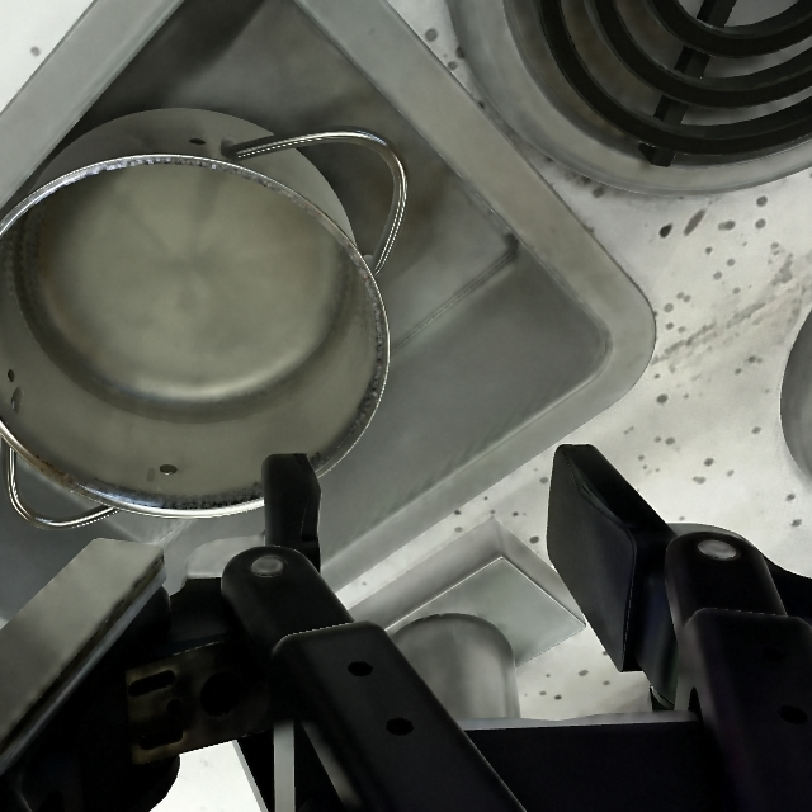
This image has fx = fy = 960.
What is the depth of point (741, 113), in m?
0.240
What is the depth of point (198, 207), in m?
0.327
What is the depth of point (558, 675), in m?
0.376
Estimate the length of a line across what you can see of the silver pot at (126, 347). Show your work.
Physical size ~ 13.5 cm
Opposite edges: (156, 517), (199, 109)
Apparent size = sqrt((199 - 156)**2 + (517 - 109)**2) = 410 px
